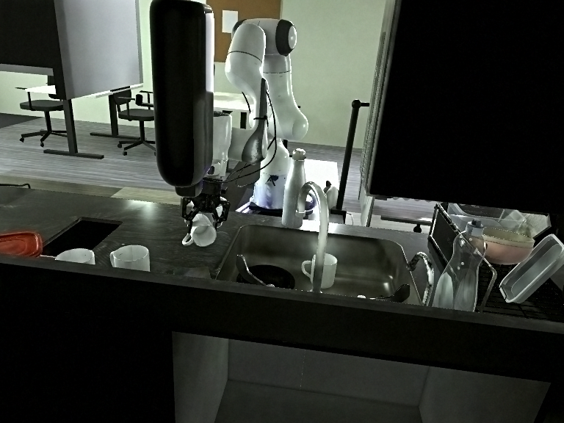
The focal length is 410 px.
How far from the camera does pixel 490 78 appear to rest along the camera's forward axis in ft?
2.024

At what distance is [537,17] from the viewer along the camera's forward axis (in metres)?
0.581

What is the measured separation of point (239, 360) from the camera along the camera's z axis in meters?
1.660

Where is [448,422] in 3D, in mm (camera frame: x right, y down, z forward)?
(543, 689, 1327)

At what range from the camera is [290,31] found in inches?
50.04

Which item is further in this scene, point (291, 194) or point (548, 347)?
point (291, 194)

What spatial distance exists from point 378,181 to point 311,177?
5.254ft

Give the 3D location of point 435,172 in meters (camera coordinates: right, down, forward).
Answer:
(0.256, -0.066, 0.681)

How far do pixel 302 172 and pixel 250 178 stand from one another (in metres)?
0.924

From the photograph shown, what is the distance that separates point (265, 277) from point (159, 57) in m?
0.808

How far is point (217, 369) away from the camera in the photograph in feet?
4.752

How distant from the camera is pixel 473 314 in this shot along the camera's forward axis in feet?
2.631

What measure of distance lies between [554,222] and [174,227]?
1.092 meters

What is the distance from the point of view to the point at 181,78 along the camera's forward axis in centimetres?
66.9

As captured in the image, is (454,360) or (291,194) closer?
(454,360)

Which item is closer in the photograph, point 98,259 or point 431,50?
point 431,50

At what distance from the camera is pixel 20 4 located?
64.5 cm
